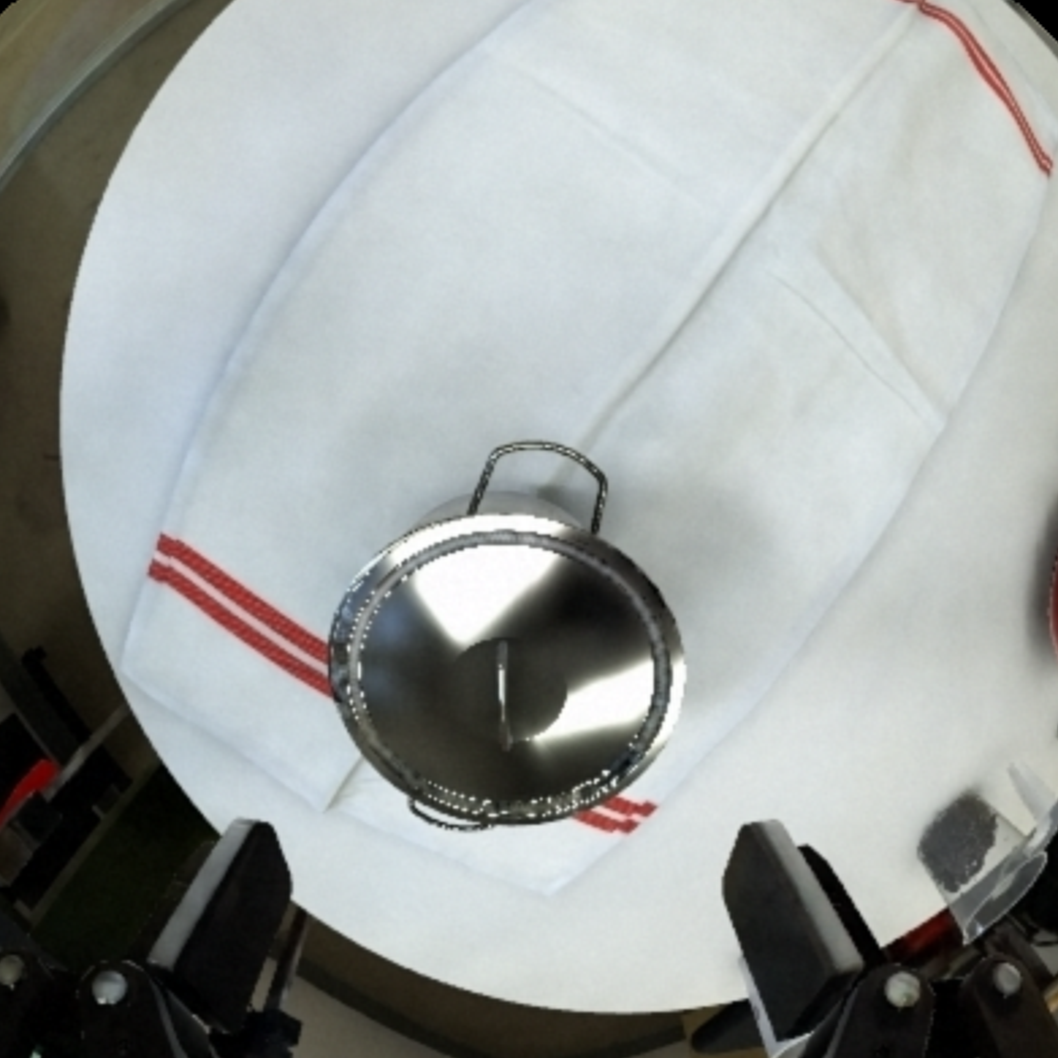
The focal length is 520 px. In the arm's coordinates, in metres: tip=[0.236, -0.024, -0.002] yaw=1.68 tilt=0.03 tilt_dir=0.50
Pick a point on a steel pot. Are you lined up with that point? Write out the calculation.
Steel pot: pixel (478, 495)
Where the gripper would land: (507, 725)
Error right in the image ≈ -0.008 m
Error up in the image ≈ 0.056 m
Image right, in the arm's axes = (cos(yaw), sin(yaw)) = (cos(1.68), sin(1.68)) = (-0.109, 0.994)
Image up, in the arm's axes = (-sin(yaw), cos(yaw)) = (-0.994, -0.109)
Move = error right · image right + error up · image up = -0.008 · (-0.109, 0.994) + 0.056 · (-0.994, -0.109) = (-0.055, -0.014) m
Target = tip + move = (0.236, -0.024) + (-0.055, -0.014) = (0.181, -0.038) m
Length of the move = √((-0.055)² + (-0.014)²) = 0.057 m
Lined up (within 0.02 m)? 0.057 ≥ 0.02, so no
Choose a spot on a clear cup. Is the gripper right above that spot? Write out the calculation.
Clear cup: pixel (1002, 872)
Where the gripper would land: (507, 725)
Error right in the image ≈ 0.319 m
Error up in the image ≈ -0.167 m
Image right, in the arm's axes = (cos(yaw), sin(yaw)) = (cos(1.68), sin(1.68)) = (-0.109, 0.994)
Image up, in the arm's axes = (-sin(yaw), cos(yaw)) = (-0.994, -0.109)
Move = error right · image right + error up · image up = 0.319 · (-0.109, 0.994) + (-0.167) · (-0.994, -0.109) = (0.131, 0.335) m
Target = tip + move = (0.236, -0.024) + (0.131, 0.335) = (0.367, 0.311) m
Length of the move = √(0.131² + 0.335²) = 0.360 m
Lined up (within 0.02 m)? 0.360 ≥ 0.02, so no
